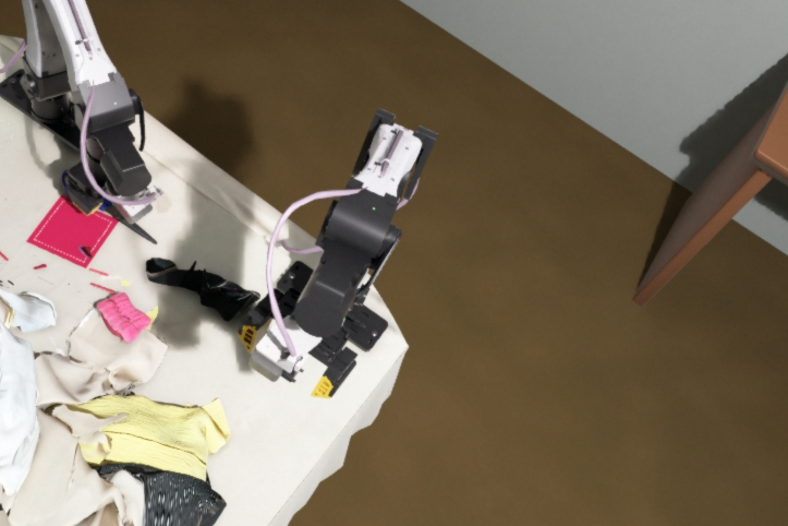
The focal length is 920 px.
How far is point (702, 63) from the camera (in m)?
2.69
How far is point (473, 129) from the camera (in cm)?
292.2
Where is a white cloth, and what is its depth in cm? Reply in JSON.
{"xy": [31, 313], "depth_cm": 143.4}
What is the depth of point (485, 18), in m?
2.99
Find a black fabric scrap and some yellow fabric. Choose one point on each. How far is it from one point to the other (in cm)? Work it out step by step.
Black fabric scrap: at (221, 291), depth: about 152.2 cm
Yellow fabric: at (166, 447), depth: about 133.3 cm
Offset across the image: about 21.9 cm
Depth offset = 152.2 - 133.3 = 18.9 cm
Straight-line distance = sqrt(offset across the image^2 + depth offset^2) = sqrt(21.9^2 + 18.9^2) = 28.9 cm
